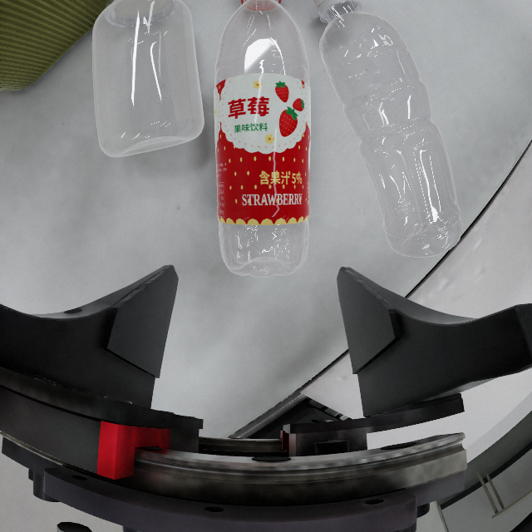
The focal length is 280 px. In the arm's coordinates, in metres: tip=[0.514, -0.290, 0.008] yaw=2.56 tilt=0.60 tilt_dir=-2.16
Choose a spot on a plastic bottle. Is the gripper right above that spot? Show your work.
Plastic bottle: pixel (263, 166)
Going straight down, the gripper lands at: (257, 247)
Error right in the image ≈ 0.005 m
Error up in the image ≈ 0.047 m
Image right, in the arm's axes = (cos(yaw), sin(yaw)) = (cos(2.56), sin(2.56)) = (-0.836, 0.549)
Image up, in the arm's axes = (-sin(yaw), cos(yaw)) = (-0.549, -0.836)
Move = error right × image right + error up × image up = 0.005 × (-0.836, 0.549) + 0.047 × (-0.549, -0.836) = (-0.030, -0.037) m
New position = tip + move = (0.514, -0.290) + (-0.030, -0.037) = (0.484, -0.327) m
Length of the move = √((-0.030)² + (-0.037)²) = 0.048 m
Lined up (within 0.02 m)? 0.048 ≥ 0.02, so no
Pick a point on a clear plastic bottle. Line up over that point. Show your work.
Clear plastic bottle: pixel (375, 73)
Going straight down, the gripper lands at: (257, 247)
Error right in the image ≈ 0.071 m
Error up in the image ≈ 0.109 m
Image right, in the arm's axes = (cos(yaw), sin(yaw)) = (cos(2.56), sin(2.56)) = (-0.836, 0.549)
Image up, in the arm's axes = (-sin(yaw), cos(yaw)) = (-0.549, -0.836)
Move = error right × image right + error up × image up = 0.071 × (-0.836, 0.549) + 0.109 × (-0.549, -0.836) = (-0.119, -0.052) m
New position = tip + move = (0.514, -0.290) + (-0.119, -0.052) = (0.395, -0.342) m
Length of the move = √((-0.119)² + (-0.052)²) = 0.130 m
Lined up before moving (within 0.02 m)? 0.130 ≥ 0.02, so no
